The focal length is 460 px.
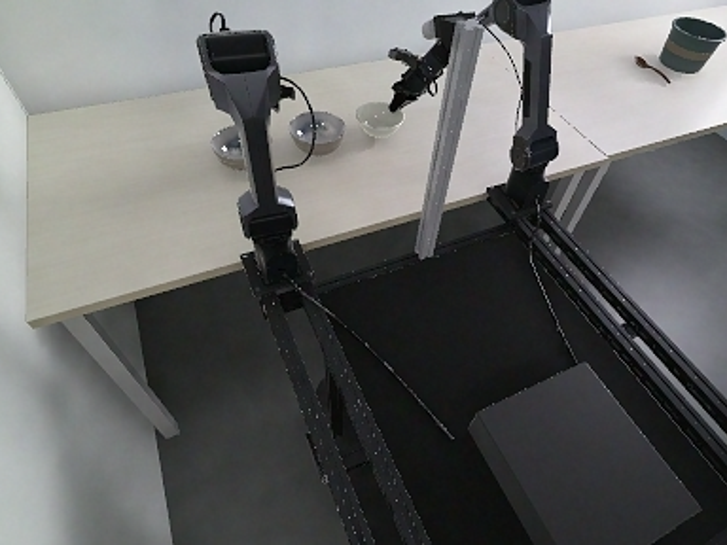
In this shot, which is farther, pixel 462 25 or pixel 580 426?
pixel 580 426

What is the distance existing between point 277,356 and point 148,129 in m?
0.846

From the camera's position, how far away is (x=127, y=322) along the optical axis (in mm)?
1612

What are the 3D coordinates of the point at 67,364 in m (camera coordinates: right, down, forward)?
(-0.615, 0.192, 0.999)

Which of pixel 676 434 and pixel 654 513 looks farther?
pixel 676 434

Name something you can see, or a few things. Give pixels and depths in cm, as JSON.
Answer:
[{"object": "flower pot", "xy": [693, 52], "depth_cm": 153.7}, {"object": "white bowl", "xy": [383, 123], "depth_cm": 128.8}]

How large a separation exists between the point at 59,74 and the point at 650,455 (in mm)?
1554

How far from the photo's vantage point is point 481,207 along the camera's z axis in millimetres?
2212

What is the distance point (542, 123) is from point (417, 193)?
0.333m

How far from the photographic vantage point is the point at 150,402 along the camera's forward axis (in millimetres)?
1296

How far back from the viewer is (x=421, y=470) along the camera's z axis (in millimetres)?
724

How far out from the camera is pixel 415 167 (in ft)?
3.939

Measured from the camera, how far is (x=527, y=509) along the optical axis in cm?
64.6

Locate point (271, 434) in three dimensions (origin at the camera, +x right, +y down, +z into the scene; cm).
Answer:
(-29.4, 52.5, 150.3)

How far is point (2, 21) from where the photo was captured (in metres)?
1.106

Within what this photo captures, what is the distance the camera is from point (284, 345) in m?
0.838

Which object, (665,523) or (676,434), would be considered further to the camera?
(676,434)

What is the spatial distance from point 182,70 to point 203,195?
0.476 meters
